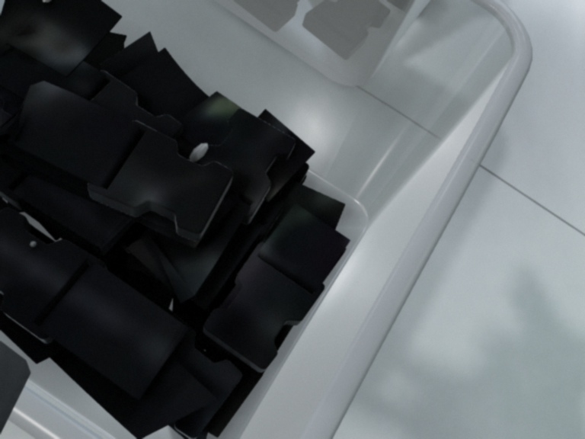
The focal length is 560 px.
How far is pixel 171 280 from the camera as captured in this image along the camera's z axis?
289 mm

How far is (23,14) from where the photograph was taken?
12.91 inches

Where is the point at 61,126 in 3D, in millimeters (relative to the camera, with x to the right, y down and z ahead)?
(-116, -46, 282)

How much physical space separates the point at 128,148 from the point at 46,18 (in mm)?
109

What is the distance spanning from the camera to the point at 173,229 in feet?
0.937

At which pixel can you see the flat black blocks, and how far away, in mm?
(31, 142), 275 mm

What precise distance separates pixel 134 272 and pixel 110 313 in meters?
0.043

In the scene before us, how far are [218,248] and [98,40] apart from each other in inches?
5.79

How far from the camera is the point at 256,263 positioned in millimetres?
318

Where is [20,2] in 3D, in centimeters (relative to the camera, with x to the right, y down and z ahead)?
(-15.8, -12.6, 32.8)

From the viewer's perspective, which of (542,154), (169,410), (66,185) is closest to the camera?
(169,410)

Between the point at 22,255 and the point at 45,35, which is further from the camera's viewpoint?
the point at 45,35

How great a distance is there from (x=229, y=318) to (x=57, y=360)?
0.286 ft

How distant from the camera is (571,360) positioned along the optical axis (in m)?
0.365

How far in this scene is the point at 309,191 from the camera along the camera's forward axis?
0.349 metres

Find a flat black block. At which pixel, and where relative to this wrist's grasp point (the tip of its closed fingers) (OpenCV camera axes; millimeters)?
(98, 339), offset (-94, 51, 173)

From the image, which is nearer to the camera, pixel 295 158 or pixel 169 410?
pixel 169 410

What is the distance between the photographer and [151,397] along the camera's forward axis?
0.272m

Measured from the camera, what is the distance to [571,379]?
0.359 m
